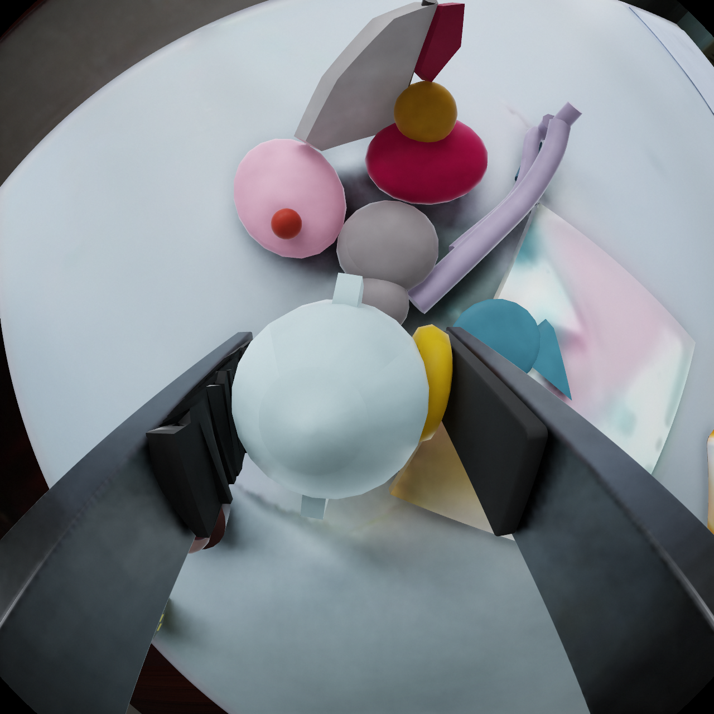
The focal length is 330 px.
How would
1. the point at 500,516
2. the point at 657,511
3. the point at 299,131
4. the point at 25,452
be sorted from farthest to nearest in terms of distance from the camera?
the point at 25,452 > the point at 299,131 > the point at 500,516 > the point at 657,511

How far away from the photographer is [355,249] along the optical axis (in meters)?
0.10

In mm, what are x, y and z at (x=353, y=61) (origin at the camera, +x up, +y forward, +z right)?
(80, 64, -1)

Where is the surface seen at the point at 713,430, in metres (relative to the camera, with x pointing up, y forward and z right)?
(-0.047, 0.117, 0.226)

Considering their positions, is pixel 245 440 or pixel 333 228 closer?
pixel 245 440

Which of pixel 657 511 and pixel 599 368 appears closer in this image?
pixel 657 511

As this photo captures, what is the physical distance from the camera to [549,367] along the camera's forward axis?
0.11m

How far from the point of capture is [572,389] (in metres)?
0.11

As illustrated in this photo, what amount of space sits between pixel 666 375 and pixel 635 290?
48 millimetres

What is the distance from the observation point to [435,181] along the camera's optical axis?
0.10 metres

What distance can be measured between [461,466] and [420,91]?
12.8cm

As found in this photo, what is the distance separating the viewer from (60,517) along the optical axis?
0.02 meters

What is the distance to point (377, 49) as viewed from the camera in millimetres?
62

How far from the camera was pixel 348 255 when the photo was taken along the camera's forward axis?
0.335 ft

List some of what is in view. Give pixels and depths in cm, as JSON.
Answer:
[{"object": "pale rounded toy", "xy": [360, 415], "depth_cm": 3.4}, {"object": "lavender curved toy", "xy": [502, 218], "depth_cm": 10.5}]

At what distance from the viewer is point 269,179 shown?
100mm

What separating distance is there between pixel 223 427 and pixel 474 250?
0.10 metres
